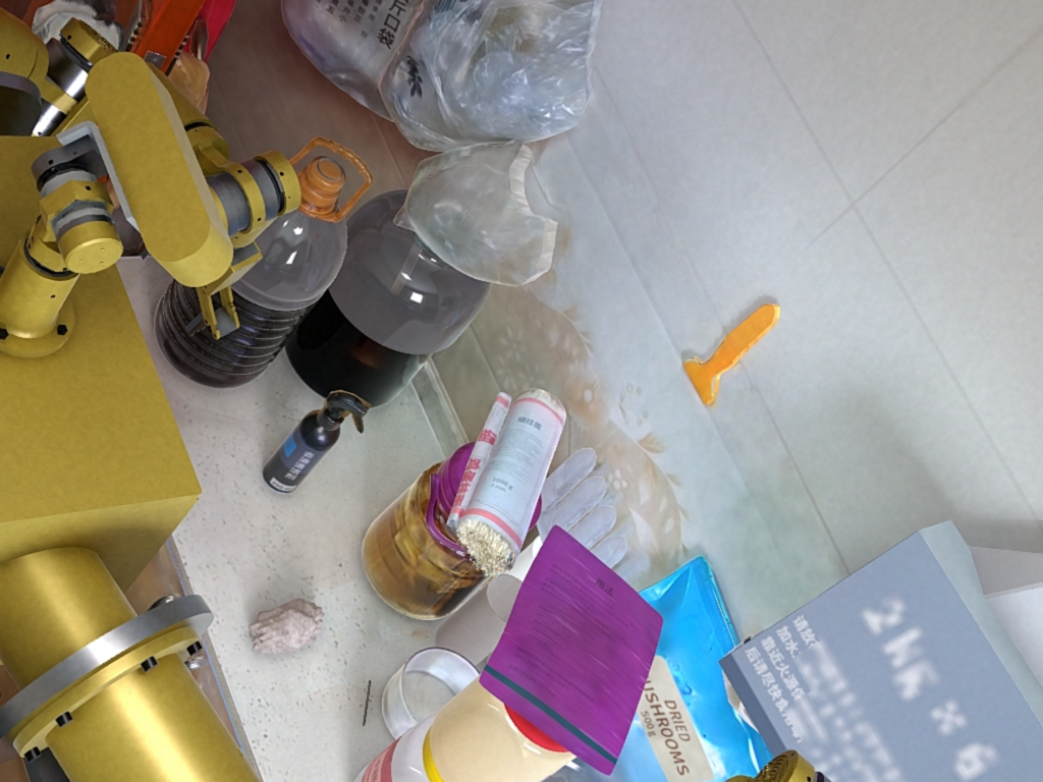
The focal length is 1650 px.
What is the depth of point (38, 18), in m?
1.98
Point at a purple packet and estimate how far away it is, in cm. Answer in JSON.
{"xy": [587, 686], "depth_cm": 165.1}
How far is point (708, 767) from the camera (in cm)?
186.6
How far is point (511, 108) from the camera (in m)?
1.91
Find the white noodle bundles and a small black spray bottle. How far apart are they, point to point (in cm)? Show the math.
White noodle bundles: at (516, 460), depth ~ 192.7 cm
Small black spray bottle: at (298, 450), depth ~ 199.3 cm
Difference across the image ~ 26.3 cm
Depth difference = 199.3 - 192.7 = 6.6 cm
Distance = sqrt(difference across the image**2 + depth difference**2) = sqrt(26.3**2 + 6.6**2) = 27.1 cm
